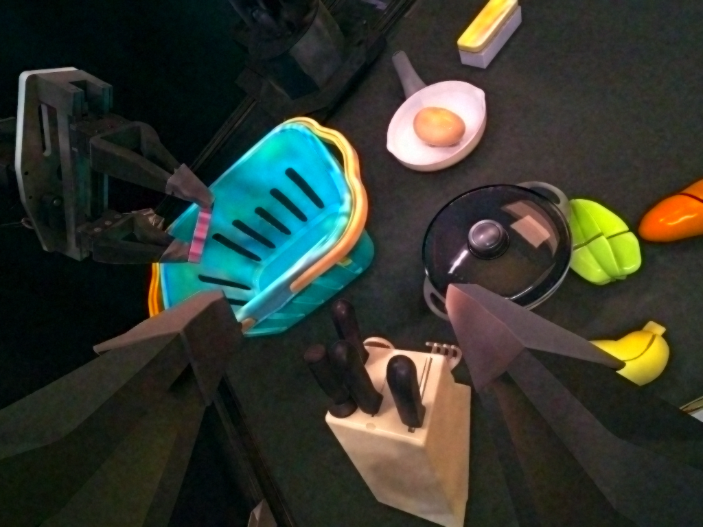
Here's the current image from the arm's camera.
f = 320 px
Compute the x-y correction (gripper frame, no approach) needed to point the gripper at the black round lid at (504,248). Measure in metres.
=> To center the black round lid at (504,248) on the tool axis, the gripper moves 0.124 m right and 0.056 m down.
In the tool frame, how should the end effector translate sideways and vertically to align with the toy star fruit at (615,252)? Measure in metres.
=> The in-plane displacement from the gripper axis to the toy star fruit at (615,252) amounts to 0.211 m right and 0.058 m down.
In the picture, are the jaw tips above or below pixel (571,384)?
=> The jaw tips appear above pixel (571,384) in the picture.
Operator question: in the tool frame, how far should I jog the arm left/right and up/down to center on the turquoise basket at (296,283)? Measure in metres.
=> The sideways and vertical offset from the gripper's axis to the turquoise basket at (296,283) is 0.047 m left and 0.094 m down.
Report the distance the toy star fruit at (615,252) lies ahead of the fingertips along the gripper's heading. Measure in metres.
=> That'd be 0.145 m.
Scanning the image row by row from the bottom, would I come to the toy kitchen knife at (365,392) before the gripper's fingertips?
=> Yes.
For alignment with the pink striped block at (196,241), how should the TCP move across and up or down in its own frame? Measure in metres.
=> The gripper should go 0.119 m left and 0.049 m down.
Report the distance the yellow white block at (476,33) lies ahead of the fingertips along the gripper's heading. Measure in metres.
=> That'd be 0.394 m.
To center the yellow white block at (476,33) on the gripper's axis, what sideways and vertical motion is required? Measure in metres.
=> To line the gripper up with the yellow white block at (476,33) in its own frame, it should move 0.153 m right and 0.113 m up.
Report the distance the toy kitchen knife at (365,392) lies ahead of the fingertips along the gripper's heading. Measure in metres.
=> That'd be 0.048 m.
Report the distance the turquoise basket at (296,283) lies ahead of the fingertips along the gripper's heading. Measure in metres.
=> That'd be 0.157 m.
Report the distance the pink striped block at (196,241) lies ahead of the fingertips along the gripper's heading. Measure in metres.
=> That'd be 0.145 m.
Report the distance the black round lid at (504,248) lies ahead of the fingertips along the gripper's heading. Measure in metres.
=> That'd be 0.149 m.
